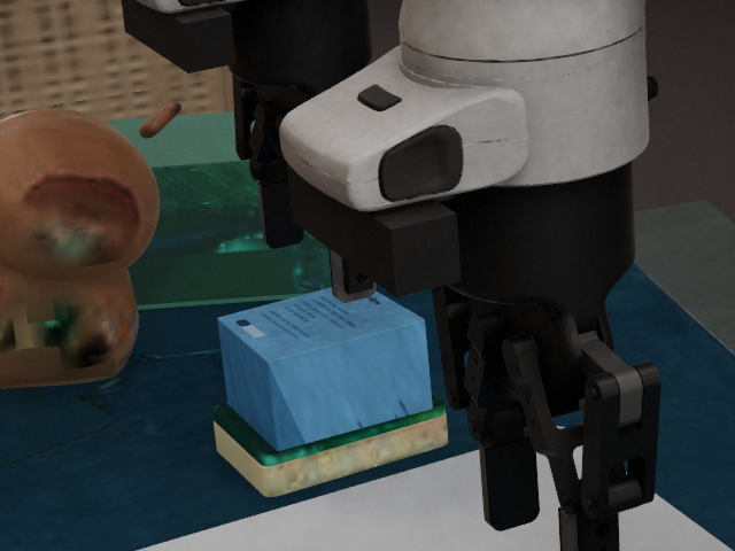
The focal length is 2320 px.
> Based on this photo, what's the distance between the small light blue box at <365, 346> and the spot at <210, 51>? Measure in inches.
7.7
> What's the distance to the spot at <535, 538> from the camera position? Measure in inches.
45.3
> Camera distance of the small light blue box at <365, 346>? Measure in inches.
48.4
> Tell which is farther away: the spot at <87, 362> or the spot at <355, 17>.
spot at <87, 362>
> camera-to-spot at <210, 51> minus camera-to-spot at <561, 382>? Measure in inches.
10.9
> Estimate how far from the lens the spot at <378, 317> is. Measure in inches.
49.1
